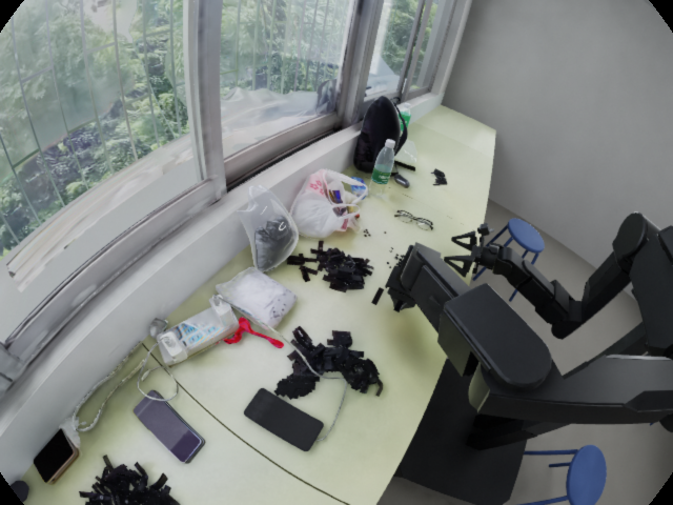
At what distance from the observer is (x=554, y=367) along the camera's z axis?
0.801 ft

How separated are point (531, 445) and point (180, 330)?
5.925ft

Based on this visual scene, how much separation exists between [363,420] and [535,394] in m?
0.37

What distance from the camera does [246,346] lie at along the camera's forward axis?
1.864 feet

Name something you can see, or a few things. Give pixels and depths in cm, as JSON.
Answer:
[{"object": "black backpack", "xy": [373, 134], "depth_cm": 102.5}, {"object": "white plastic bag", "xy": [309, 208], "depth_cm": 80.4}, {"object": "white charger", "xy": [172, 342], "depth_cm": 45.7}, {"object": "black smartphone", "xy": [291, 424], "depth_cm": 46.3}]

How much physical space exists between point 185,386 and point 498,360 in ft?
1.87

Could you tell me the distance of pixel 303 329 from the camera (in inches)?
24.34

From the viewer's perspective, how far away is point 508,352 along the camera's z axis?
0.27 meters

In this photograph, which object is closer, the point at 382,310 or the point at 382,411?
the point at 382,411

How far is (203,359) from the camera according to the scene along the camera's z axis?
52.7 cm

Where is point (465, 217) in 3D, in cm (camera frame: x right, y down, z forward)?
(52.6, -14.4, 104.1)

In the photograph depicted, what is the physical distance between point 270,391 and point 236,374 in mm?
84

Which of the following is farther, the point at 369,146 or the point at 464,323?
the point at 369,146

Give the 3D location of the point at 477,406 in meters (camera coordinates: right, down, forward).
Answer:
(0.187, 0.204, 0.294)

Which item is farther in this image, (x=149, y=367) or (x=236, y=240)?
(x=236, y=240)

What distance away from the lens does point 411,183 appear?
44.92 inches

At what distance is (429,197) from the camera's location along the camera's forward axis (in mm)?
1091

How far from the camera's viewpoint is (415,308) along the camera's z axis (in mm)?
707
